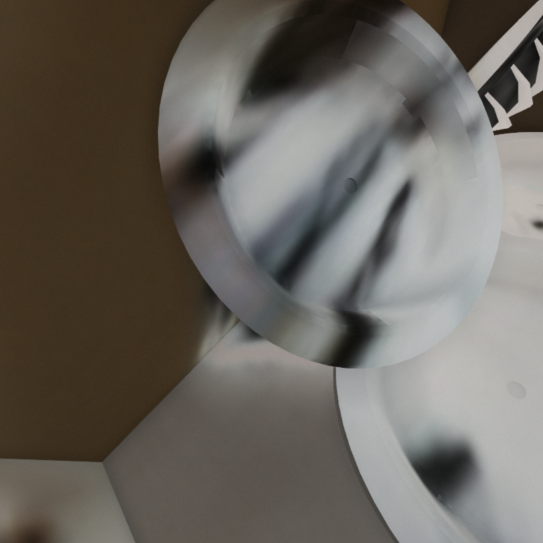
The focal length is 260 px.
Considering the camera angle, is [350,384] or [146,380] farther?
[146,380]

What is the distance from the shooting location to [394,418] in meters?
0.120

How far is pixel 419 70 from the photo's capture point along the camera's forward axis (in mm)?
123

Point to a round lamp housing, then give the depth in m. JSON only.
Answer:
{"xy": [266, 182], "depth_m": 0.115}

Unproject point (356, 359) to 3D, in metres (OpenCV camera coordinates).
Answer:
(0.035, 0.035, 0.101)

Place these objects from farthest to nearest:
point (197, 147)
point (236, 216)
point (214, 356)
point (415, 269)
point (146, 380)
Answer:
point (214, 356) → point (146, 380) → point (415, 269) → point (236, 216) → point (197, 147)

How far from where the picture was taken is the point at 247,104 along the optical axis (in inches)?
4.46

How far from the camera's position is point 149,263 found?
0.123 m

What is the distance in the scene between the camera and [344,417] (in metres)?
0.109

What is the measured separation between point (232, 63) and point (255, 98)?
0.022m

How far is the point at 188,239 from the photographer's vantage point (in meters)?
0.086

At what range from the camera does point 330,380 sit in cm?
15.7

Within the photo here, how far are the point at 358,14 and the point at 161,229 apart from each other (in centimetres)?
12.9

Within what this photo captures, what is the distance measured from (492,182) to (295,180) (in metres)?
0.107

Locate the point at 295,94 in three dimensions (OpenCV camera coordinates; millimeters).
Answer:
(12, -84, 120)

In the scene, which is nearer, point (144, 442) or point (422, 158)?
point (422, 158)

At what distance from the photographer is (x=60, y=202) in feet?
0.297

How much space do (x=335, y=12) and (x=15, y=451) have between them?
0.230 metres
